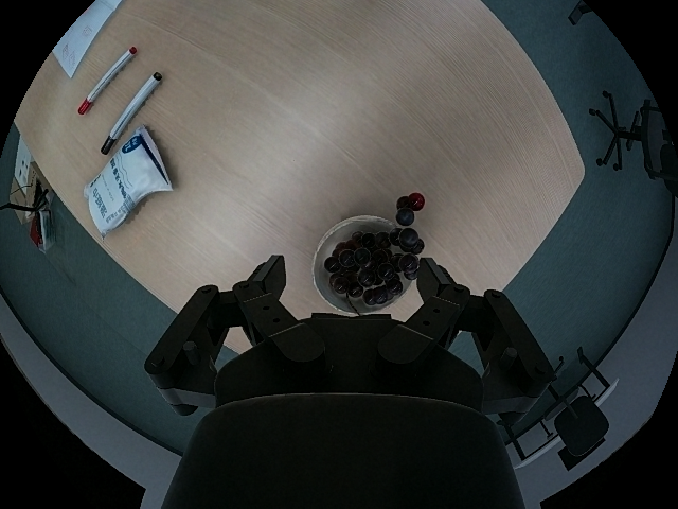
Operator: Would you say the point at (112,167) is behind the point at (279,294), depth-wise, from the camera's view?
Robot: Yes
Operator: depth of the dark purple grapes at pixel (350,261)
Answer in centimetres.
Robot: Around 25 centimetres
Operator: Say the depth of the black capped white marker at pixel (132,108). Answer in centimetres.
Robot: Around 20 centimetres
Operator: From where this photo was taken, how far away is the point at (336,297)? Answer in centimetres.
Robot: Around 29 centimetres
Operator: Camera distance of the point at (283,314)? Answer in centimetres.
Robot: Around 8 centimetres
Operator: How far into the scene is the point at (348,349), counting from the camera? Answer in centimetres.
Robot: Around 7 centimetres
